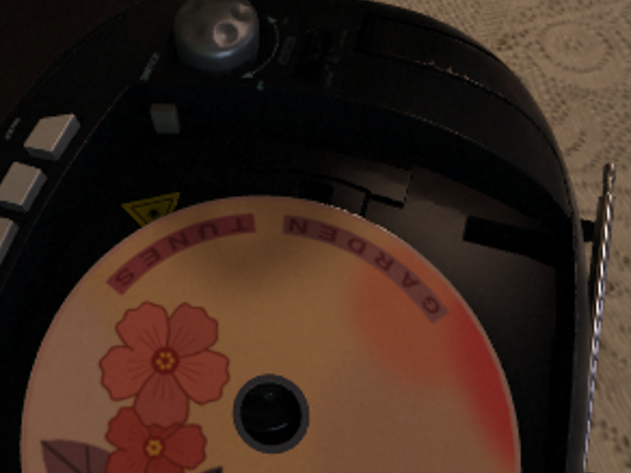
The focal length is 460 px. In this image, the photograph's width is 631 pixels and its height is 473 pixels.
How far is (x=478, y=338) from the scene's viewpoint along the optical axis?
5.07 inches

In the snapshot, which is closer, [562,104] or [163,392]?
[163,392]

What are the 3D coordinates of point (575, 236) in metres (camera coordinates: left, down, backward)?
(-0.067, 0.002, -0.147)

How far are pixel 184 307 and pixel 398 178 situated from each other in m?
0.076

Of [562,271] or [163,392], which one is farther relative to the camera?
[562,271]

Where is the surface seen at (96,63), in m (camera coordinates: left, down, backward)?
(0.069, -0.053, -0.136)

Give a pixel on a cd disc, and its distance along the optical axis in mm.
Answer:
[422, 407], 117 mm

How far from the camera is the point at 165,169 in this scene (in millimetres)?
143

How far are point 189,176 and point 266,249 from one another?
1.56 inches

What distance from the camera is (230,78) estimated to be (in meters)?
0.138

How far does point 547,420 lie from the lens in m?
0.135

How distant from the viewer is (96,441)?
94mm

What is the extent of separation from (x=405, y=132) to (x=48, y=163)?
10.2 cm

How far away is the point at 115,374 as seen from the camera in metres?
0.101

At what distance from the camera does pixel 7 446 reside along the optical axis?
0.101 metres

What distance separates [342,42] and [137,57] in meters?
0.062

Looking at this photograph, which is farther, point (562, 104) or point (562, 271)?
point (562, 104)

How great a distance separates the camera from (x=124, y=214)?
0.135m
